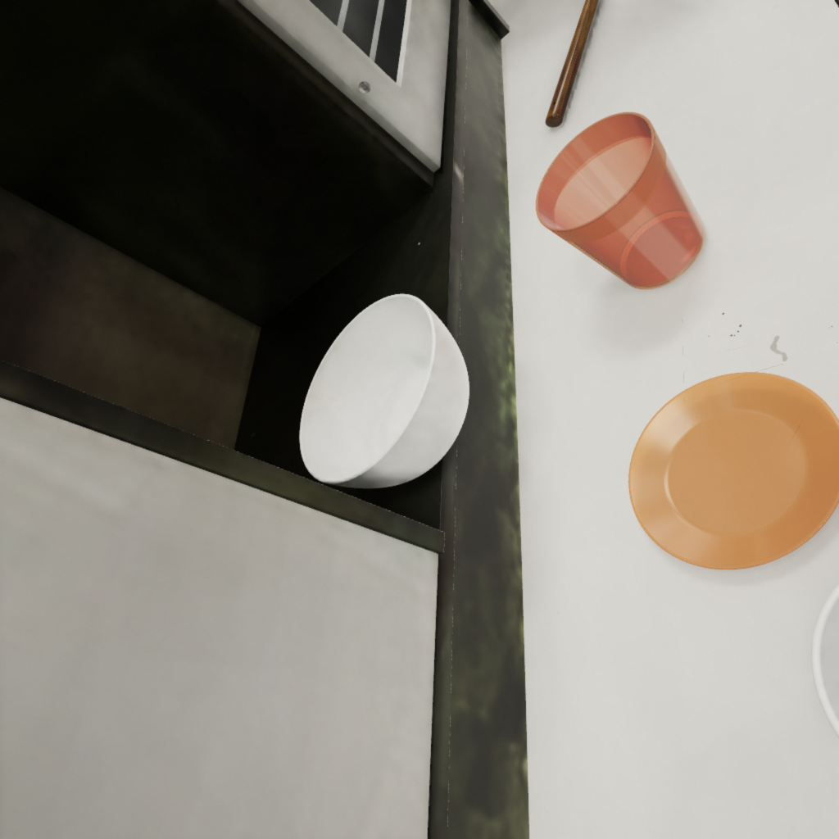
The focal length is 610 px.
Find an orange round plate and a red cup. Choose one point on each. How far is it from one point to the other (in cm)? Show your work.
Orange round plate: pixel (764, 450), depth ≈ 29.7 cm
Red cup: pixel (626, 208), depth ≈ 32.1 cm
Gap in the image plane ≈ 13.9 cm
Depth gap = 32.1 − 29.7 = 2.4 cm
Straight-line distance = √(gap in the image plane² + depth gap²) = √(13.9² + 2.4²) = 14.1 cm
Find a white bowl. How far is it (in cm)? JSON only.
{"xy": [419, 383], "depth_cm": 38.5}
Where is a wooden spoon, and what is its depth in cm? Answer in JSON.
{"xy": [558, 97], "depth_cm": 52.5}
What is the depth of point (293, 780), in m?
0.22
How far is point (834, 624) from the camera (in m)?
0.19
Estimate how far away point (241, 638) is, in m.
0.23
